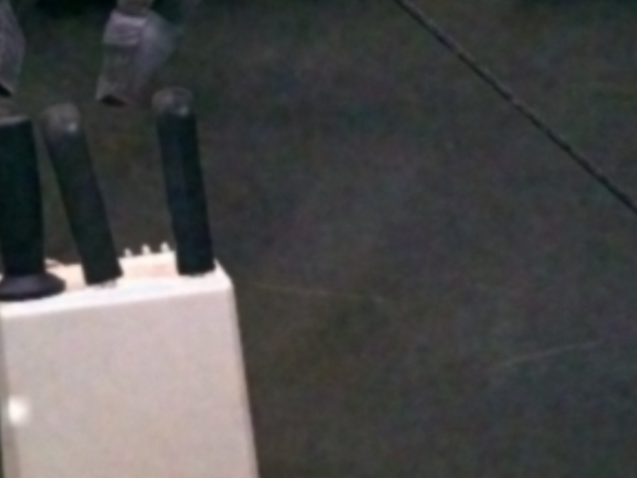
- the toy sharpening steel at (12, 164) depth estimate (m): 1.13
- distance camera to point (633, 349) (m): 1.31
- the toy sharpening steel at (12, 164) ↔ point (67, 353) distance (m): 0.06
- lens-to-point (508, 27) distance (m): 1.44
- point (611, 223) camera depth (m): 1.36
